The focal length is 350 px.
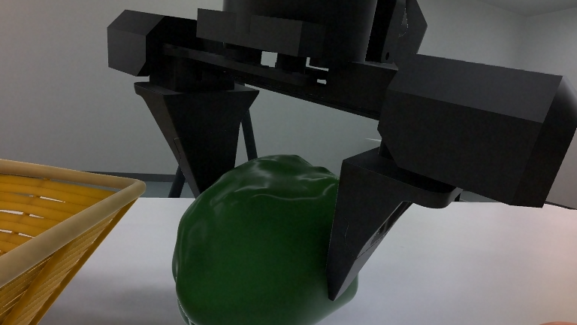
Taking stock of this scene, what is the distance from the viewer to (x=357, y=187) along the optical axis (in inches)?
3.97

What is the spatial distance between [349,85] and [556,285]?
340mm

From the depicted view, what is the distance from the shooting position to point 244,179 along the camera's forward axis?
0.150 m

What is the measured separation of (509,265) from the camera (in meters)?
0.365

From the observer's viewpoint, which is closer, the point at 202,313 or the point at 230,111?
the point at 202,313

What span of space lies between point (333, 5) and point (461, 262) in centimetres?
33.5

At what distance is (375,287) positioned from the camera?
0.926 feet

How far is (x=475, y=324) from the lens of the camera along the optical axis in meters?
0.244

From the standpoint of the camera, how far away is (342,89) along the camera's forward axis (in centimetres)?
12.4

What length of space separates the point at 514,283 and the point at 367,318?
0.576 ft

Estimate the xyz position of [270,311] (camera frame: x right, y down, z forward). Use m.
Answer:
(-0.006, 0.053, 0.124)

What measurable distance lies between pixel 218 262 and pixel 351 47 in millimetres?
88

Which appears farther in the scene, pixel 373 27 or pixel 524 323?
pixel 524 323

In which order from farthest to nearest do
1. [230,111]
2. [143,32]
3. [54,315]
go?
[54,315]
[230,111]
[143,32]

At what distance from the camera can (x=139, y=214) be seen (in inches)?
15.29

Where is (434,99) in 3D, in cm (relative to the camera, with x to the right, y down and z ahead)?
(3.4, -1.4, 8.1)

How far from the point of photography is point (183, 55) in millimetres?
153
